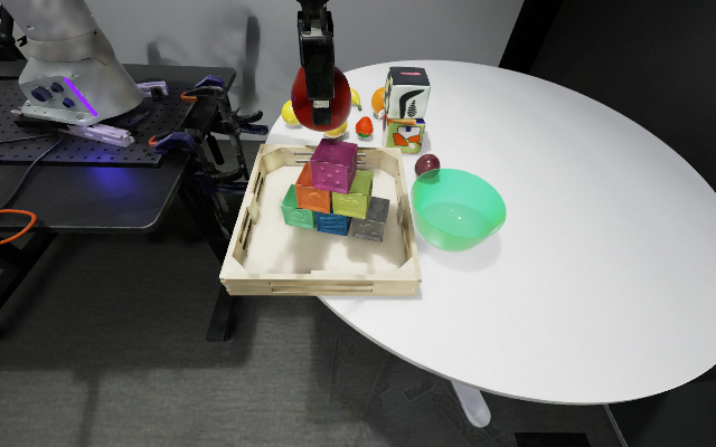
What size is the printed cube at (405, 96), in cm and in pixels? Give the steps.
Real size: about 10.8 cm
Edges: (400, 122), (411, 67)
Size in the image = sqrt((411 - 400)^2 + (122 - 67)^2) = 56 px
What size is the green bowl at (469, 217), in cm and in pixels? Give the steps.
Real size: about 15.3 cm
Edges: (411, 210), (506, 210)
Size in the image = 506 - 411 = 95 px
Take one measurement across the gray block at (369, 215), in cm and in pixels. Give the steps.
Real size: about 7.4 cm
Edges: (365, 239), (373, 196)
Size in the image = sqrt((373 - 365)^2 + (239 - 196)^2) = 44 px
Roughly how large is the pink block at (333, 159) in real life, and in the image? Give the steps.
Real size: about 7.3 cm
Edges: (329, 190), (337, 140)
Size in the image = sqrt((337 - 329)^2 + (190 - 140)^2) = 51 px
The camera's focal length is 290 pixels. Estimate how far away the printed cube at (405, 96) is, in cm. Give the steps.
Distance = focal length * real size / size in the image = 290 * 10.8 / 56 = 55.9 cm
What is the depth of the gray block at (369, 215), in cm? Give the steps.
Distance = focal length * real size / size in the image = 290 * 7.4 / 44 = 48.8 cm
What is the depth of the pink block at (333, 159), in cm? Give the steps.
Distance = focal length * real size / size in the image = 290 * 7.3 / 51 = 41.5 cm
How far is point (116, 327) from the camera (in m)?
1.115
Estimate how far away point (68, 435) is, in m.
0.910
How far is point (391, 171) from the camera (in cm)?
61.3
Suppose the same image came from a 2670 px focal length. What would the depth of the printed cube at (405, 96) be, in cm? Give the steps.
Distance = focal length * real size / size in the image = 2670 * 10.8 / 56 = 514.9 cm
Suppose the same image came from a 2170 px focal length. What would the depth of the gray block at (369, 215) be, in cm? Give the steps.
Distance = focal length * real size / size in the image = 2170 * 7.4 / 44 = 365.0 cm
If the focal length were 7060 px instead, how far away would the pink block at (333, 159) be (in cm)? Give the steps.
Distance = focal length * real size / size in the image = 7060 * 7.3 / 51 = 1010.5 cm
